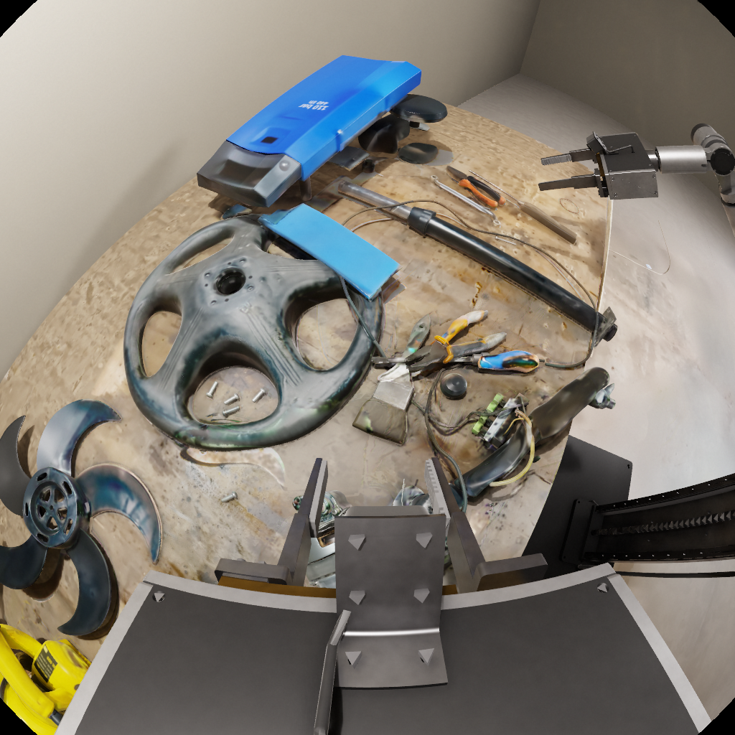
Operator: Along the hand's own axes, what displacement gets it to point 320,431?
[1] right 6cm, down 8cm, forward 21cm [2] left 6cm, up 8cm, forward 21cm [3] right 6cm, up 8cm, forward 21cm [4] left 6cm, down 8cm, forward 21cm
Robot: [4] left 6cm, down 8cm, forward 21cm
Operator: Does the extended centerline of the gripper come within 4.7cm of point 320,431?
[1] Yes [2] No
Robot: [2] No
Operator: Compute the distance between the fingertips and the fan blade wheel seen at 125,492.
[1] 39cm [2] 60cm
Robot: [1] 39cm
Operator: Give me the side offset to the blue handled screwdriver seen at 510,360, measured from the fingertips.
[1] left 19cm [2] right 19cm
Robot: [2] right 19cm
